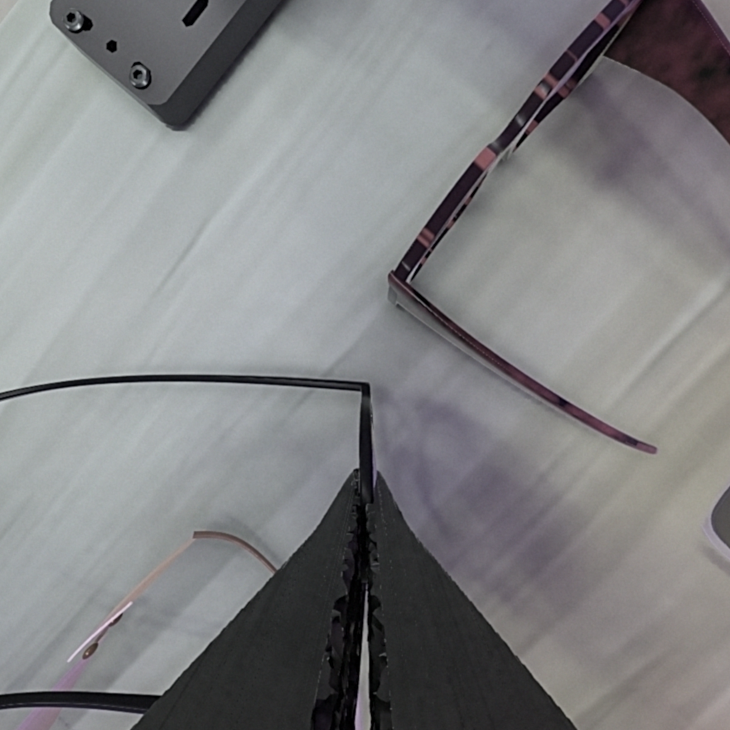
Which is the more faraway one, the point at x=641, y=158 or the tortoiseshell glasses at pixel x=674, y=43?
The point at x=641, y=158 is more distant.

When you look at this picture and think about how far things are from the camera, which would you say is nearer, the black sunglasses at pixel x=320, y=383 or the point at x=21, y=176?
The black sunglasses at pixel x=320, y=383 is in front.

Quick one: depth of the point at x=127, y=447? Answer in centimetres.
Estimated at 14.0 cm.

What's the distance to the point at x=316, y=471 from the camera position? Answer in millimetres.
The depth is 131 mm.

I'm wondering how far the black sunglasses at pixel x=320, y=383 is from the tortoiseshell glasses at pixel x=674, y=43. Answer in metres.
The distance is about 0.183 m.

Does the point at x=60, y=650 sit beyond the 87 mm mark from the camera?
Yep

